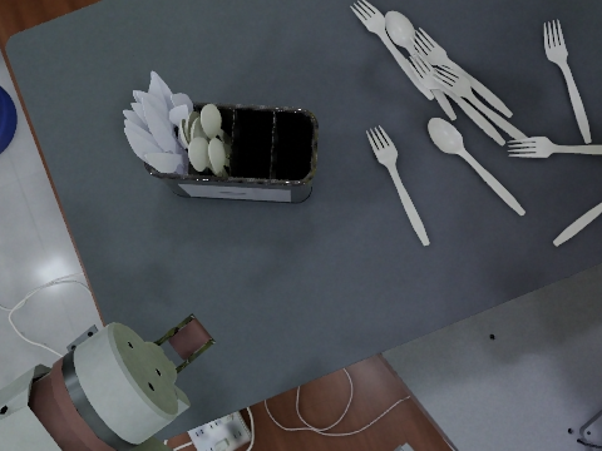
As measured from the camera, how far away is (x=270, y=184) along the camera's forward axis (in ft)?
1.898

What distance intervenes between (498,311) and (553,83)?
471 mm

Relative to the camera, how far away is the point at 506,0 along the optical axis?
74.3 cm

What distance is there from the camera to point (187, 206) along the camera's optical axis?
706mm

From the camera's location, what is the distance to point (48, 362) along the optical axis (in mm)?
1549

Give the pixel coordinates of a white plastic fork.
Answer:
(496, 135)

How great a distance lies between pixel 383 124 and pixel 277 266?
23.2cm

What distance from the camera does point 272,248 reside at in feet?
2.300

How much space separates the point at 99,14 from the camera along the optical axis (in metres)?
0.733

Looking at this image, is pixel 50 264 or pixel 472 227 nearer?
pixel 472 227

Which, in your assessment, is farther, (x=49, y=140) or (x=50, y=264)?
(x=50, y=264)

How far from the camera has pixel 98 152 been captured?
28.02 inches

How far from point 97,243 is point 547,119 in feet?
1.996

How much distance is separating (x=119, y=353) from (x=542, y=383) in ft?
3.305

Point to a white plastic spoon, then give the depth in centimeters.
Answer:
(454, 145), 71.5 centimeters

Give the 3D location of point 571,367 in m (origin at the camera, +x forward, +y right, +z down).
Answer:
(1.033, 0.504, 0.266)

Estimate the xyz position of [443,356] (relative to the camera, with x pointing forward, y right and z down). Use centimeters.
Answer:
(103.2, 26.7, 24.6)

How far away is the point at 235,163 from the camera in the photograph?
61.8 cm

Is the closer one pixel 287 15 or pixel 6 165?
pixel 287 15
